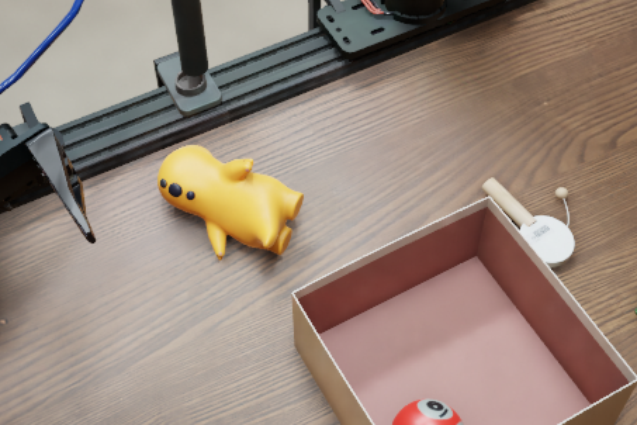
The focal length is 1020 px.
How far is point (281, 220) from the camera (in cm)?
90.3
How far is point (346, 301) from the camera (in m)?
0.859
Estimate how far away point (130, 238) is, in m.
0.944
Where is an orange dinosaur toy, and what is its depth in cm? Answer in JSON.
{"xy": [211, 192], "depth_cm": 91.1}
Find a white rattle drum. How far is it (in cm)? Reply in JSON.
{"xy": [556, 246], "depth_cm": 91.6}
